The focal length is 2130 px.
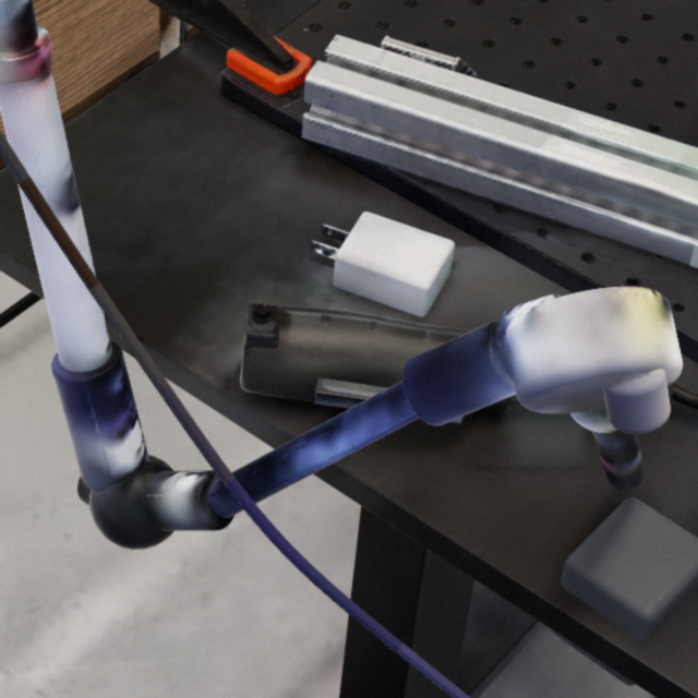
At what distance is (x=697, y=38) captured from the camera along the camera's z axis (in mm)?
1127

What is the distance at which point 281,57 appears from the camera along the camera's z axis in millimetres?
1068

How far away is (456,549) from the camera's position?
90.0 centimetres

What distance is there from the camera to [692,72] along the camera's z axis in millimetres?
1107

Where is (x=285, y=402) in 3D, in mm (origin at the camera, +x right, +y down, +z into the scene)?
(-28, 24, 945)

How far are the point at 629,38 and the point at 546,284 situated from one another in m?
0.184

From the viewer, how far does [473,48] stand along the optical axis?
1108 mm

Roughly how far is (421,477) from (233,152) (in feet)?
0.735

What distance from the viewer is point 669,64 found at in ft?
3.642

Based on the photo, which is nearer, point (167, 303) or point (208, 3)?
point (167, 303)

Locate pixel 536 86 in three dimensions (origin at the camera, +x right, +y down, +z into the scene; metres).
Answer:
(0.096, -0.134, 1.090)

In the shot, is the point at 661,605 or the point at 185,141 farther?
the point at 185,141

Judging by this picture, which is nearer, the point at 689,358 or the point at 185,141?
the point at 689,358

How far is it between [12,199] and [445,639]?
645 millimetres

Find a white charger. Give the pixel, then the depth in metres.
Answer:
(383, 256), 0.983 metres

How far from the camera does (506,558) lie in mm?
893

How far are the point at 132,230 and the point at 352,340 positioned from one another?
0.151 meters

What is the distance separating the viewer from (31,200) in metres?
0.605
